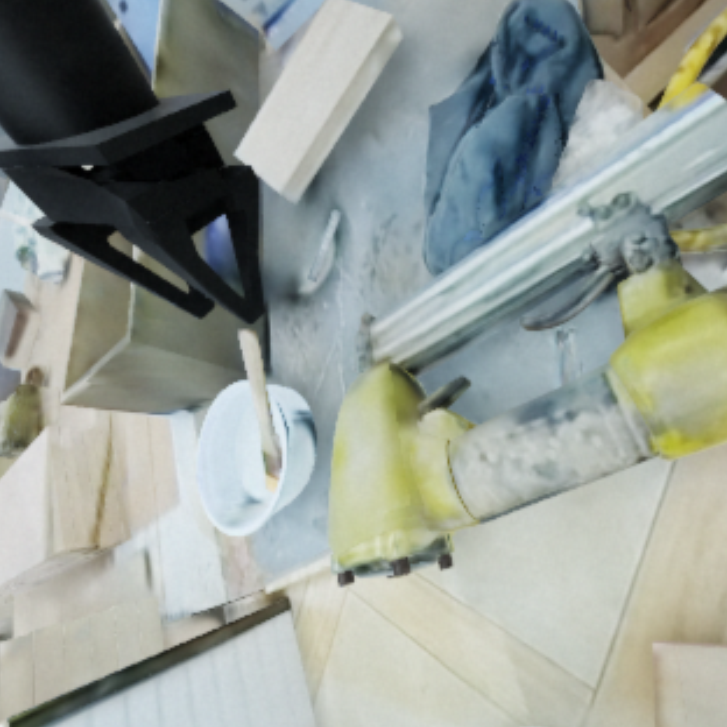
Determine whether the dark blue rag @ column 527, row 96 or the small wooden block @ column 355, row 50 is closer to the camera. The dark blue rag.
Point column 581, row 385 vs point column 495, row 40: is the first one farther from the camera? True or false? False
Depth to point column 681, row 700, please. It's about 8.4 centimetres away.
Tell me the distance from the viewpoint to point column 117, row 61. It's 17.7 centimetres away.
From where this photo was taken, how far away is point column 227, row 292? 22.4 centimetres, roughly.
